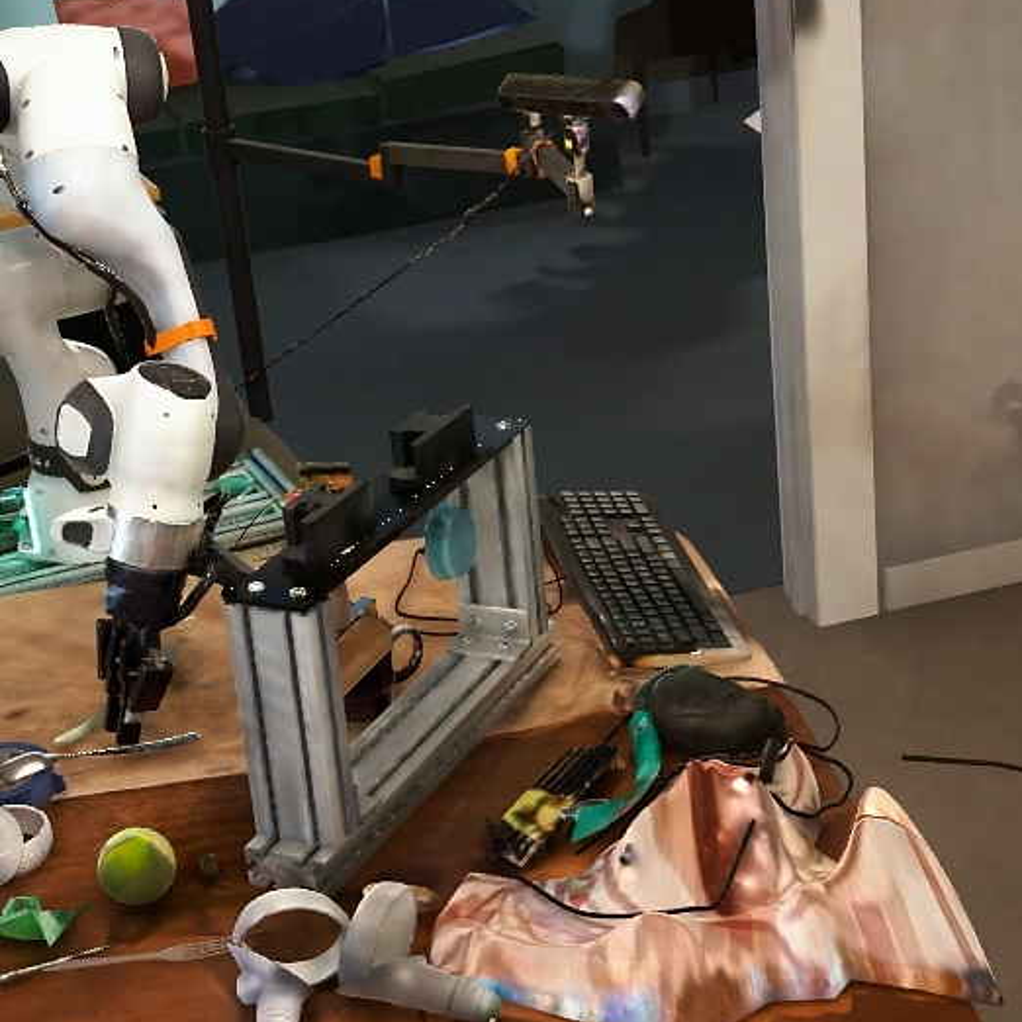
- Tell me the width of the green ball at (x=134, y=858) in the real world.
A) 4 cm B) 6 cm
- B) 6 cm
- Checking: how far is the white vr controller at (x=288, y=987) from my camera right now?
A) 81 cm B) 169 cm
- B) 169 cm
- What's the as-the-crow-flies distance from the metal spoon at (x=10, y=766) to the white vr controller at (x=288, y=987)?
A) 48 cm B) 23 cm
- A) 48 cm
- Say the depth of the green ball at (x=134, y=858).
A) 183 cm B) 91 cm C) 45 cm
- A) 183 cm
